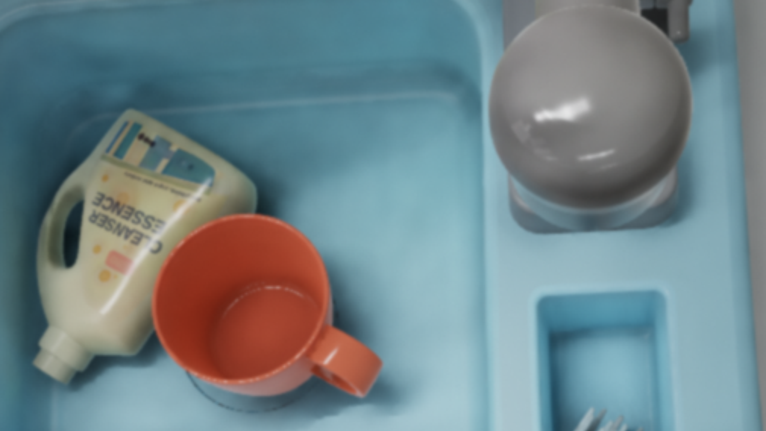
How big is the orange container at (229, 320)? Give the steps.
True span ≈ 6.1 cm
Opposite edges: (198, 227), (292, 388)
Span in pixels = sqrt((292 - 198)^2 + (388 - 227)^2) = 186 px
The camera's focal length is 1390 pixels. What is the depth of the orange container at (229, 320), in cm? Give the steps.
Depth = focal length * true span / span in pixels = 1390 * 6.1 / 186 = 45.6 cm
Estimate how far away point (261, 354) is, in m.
0.478
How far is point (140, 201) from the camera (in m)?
0.467
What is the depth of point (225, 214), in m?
0.466
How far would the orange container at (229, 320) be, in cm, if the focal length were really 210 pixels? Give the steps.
Depth = focal length * true span / span in pixels = 210 * 6.1 / 186 = 6.9 cm
